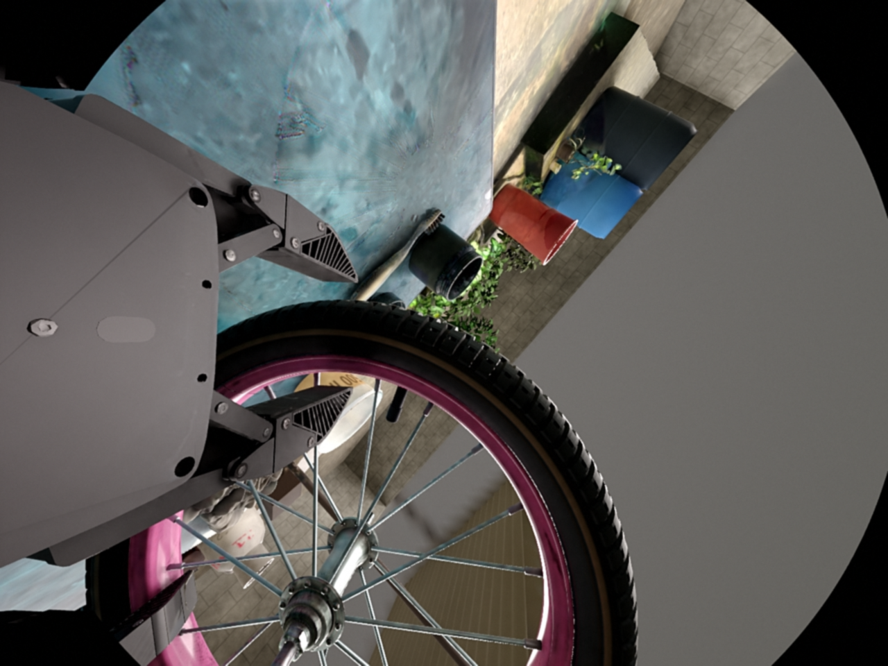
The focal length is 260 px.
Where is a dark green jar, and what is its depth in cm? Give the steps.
Pixel: (450, 268)
Opposite edges: (426, 285), (462, 237)
Size in pixels = sqrt((462 - 426)^2 + (285 - 237)^2) = 60 px
True size ≈ 8.4 cm
Distance from the camera = focal length * true size / size in pixels = 260 * 8.4 / 60 = 36.4 cm
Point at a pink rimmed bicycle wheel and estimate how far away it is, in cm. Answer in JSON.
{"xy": [499, 414], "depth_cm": 15.6}
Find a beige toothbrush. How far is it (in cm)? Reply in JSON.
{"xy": [363, 288], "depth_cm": 32.3}
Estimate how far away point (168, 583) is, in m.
0.21
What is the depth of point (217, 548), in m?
0.19
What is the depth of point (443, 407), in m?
0.17
